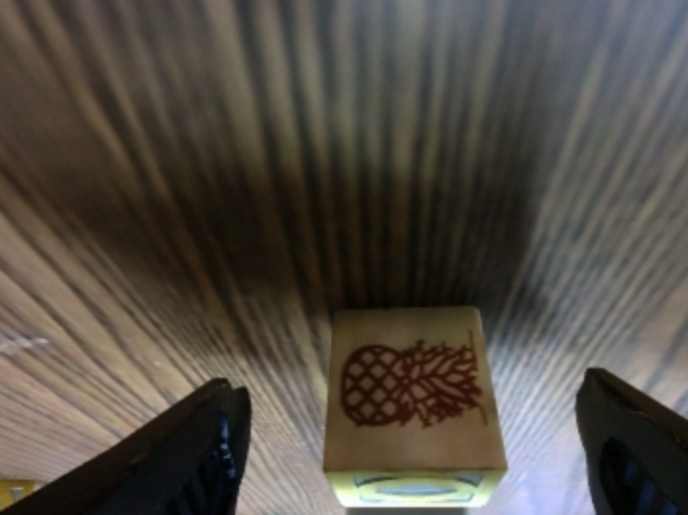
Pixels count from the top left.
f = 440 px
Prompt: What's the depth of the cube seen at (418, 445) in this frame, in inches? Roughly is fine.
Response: 3 inches

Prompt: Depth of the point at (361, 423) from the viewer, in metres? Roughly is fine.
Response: 0.08 metres

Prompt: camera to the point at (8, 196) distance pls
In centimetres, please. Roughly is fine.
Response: 7 centimetres

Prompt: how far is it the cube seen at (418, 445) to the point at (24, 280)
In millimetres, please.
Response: 79 millimetres

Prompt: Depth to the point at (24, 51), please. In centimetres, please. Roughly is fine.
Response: 5 centimetres

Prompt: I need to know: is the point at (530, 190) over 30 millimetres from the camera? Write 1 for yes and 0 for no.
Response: 1

